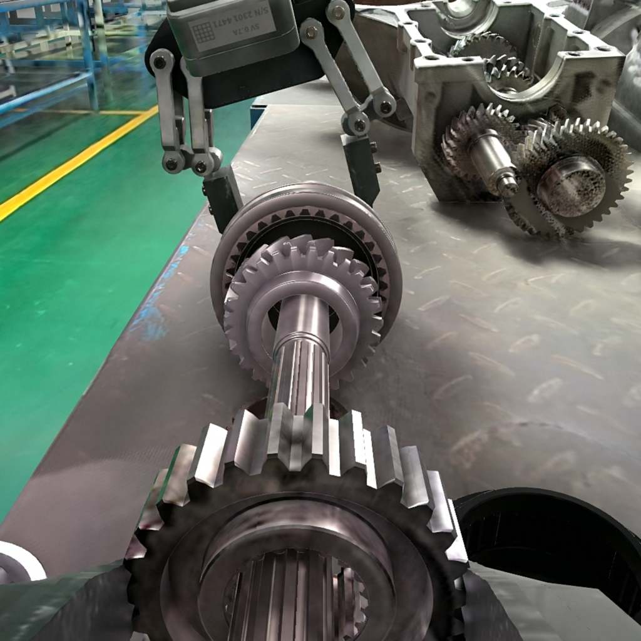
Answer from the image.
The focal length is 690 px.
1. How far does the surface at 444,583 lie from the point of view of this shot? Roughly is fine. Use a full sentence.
As far as I can tell, the surface at 444,583 is 11 cm from the camera.
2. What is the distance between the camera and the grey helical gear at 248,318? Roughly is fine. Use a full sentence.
The grey helical gear at 248,318 appears at a camera distance of 24 cm.
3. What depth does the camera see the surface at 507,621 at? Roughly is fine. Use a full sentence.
Looking through the camera, the surface at 507,621 is about 8 cm away.
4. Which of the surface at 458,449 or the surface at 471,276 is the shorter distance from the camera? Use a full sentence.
The surface at 458,449 and the surface at 471,276 differ in depth, and the closer of them is the surface at 458,449.
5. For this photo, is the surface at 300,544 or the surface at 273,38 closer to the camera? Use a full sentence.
In this photo, of the surface at 300,544 and the surface at 273,38, the one closer to the camera is the surface at 300,544.
